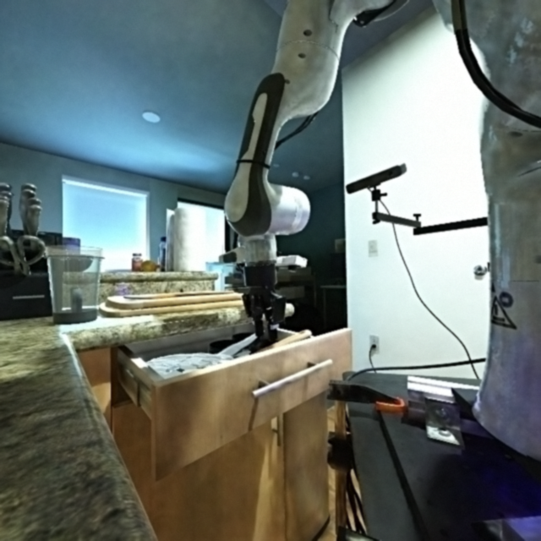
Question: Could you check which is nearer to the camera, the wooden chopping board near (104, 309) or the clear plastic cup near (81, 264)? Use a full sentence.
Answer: For the wooden chopping board near (104, 309) versus the clear plastic cup near (81, 264), closer to the camera is the clear plastic cup.

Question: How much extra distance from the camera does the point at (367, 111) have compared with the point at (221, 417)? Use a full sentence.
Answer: Along the optical axis, the point at (367, 111) is offset behind the point at (221, 417) by 1462 mm.

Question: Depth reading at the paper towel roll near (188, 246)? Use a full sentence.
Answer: In this image, the depth of the paper towel roll near (188, 246) is roughly 1068 mm.

